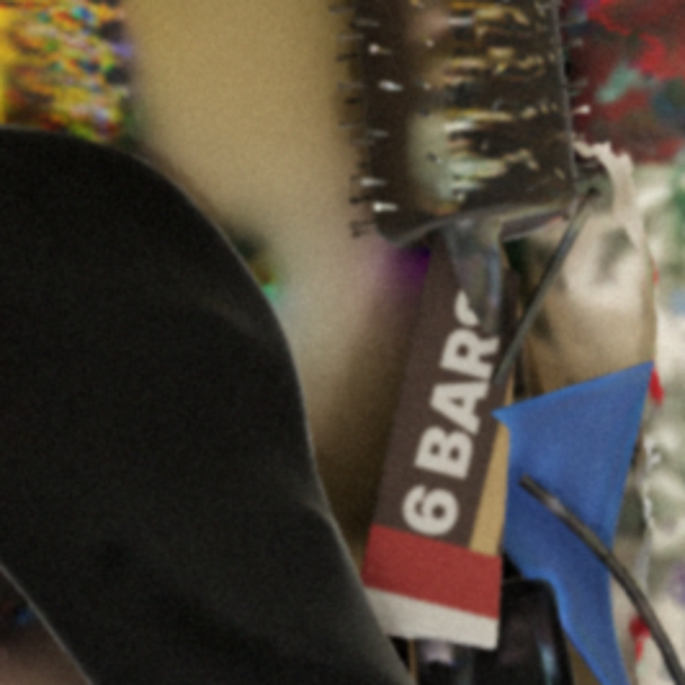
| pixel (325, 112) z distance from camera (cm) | 76.3 |
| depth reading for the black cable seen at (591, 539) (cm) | 71.7 |
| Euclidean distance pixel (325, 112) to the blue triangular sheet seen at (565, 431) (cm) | 10.0 |
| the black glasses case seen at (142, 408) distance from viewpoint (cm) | 69.0 |
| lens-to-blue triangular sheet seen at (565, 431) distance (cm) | 72.7 |
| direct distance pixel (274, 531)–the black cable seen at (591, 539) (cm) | 8.3 |
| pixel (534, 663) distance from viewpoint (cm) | 70.8 |
